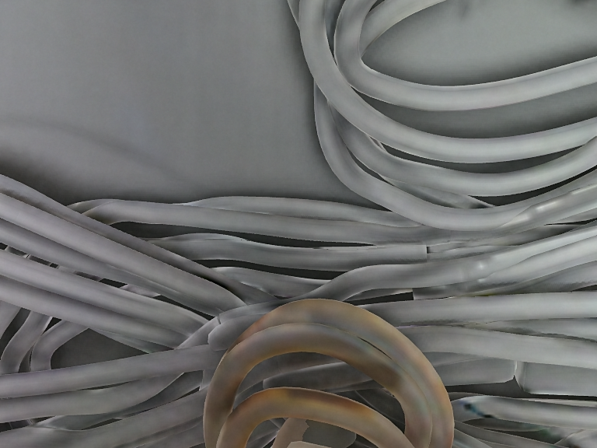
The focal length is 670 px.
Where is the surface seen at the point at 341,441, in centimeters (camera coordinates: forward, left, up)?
(8.6, -0.6, -2.8)

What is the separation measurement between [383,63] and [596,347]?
0.173 feet

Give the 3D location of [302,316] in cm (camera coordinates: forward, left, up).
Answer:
(7.8, -0.1, -1.1)

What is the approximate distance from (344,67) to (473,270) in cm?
3.5

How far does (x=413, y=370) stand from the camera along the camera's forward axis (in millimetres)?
80

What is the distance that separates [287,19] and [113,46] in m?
0.029

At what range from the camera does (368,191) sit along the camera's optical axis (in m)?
0.102

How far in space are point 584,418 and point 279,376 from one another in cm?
4.9

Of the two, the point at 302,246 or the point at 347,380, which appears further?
the point at 302,246

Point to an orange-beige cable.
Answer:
(262, 338)

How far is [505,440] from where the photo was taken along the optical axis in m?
0.109

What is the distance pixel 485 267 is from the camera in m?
0.096

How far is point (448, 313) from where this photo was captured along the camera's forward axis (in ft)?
0.300

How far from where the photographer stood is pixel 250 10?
10.6cm

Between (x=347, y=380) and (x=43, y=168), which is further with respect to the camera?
(x=43, y=168)

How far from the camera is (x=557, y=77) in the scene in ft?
0.306

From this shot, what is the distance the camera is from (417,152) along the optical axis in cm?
9.5
